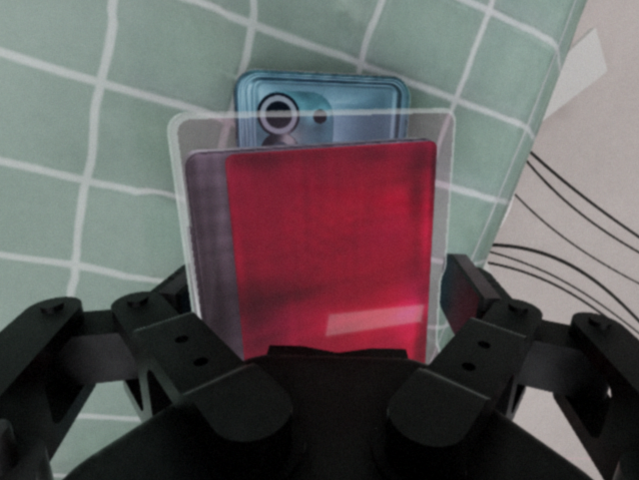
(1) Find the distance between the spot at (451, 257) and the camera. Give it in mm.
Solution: Approximately 139 mm
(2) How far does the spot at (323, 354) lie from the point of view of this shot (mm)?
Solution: Approximately 88 mm
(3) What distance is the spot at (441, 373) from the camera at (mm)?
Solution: Approximately 71 mm
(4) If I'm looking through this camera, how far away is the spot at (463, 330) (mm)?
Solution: Approximately 84 mm
